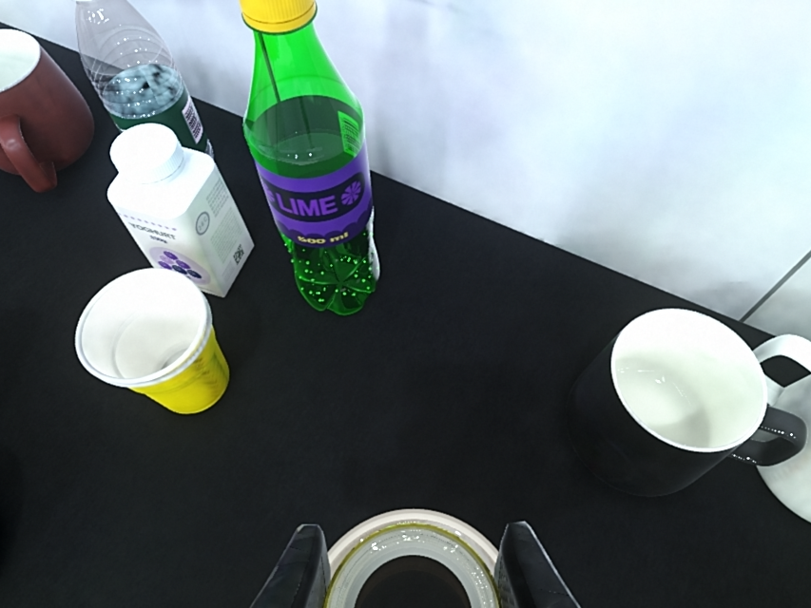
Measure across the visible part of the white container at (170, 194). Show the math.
Actual size ≈ 13.1 cm
Edges: (128, 129), (230, 286)
Apparent size = sqrt((230 - 128)^2 + (286 - 129)^2) = 187 px
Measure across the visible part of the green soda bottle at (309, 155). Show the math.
Actual size ≈ 5.8 cm
Edges: (254, 161), (366, 150)
Apparent size = sqrt((366 - 254)^2 + (161 - 150)^2) = 113 px
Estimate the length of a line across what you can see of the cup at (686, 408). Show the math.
Actual size ≈ 11.6 cm
Edges: (596, 476), (755, 357)
Apparent size = sqrt((755 - 596)^2 + (476 - 357)^2) = 199 px
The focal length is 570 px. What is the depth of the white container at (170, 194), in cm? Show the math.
Depth = focal length * actual size / apparent size = 570 * 13.1 / 187 = 39.9 cm
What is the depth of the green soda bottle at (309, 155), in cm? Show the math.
Depth = focal length * actual size / apparent size = 570 * 5.8 / 113 = 29.3 cm
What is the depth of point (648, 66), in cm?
30.7
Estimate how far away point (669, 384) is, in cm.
39.3
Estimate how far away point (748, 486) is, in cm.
36.8
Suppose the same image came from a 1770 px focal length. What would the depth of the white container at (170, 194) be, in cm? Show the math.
Depth = focal length * actual size / apparent size = 1770 * 13.1 / 187 = 124.0 cm
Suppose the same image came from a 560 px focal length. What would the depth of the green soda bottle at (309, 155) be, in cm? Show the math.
Depth = focal length * actual size / apparent size = 560 * 5.8 / 113 = 28.7 cm
